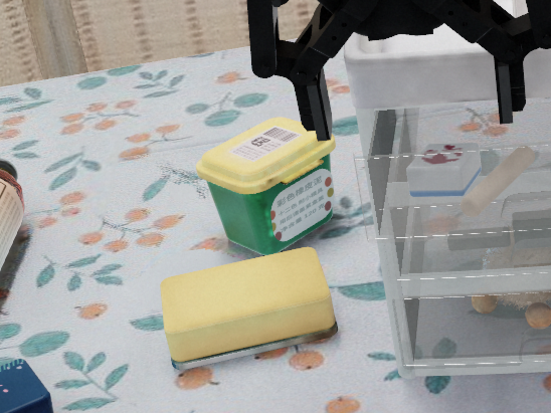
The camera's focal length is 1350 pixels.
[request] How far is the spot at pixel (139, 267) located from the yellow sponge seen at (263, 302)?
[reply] 16.4 cm.
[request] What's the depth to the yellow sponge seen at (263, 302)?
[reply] 88.4 cm.
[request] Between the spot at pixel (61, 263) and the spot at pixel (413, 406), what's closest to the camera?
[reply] The spot at pixel (413, 406).
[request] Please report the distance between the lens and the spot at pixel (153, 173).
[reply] 115.6 cm.
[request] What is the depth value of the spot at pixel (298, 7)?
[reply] 158.7 cm.
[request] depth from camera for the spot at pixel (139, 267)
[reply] 101.7 cm.
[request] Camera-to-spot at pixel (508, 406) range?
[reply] 79.8 cm.
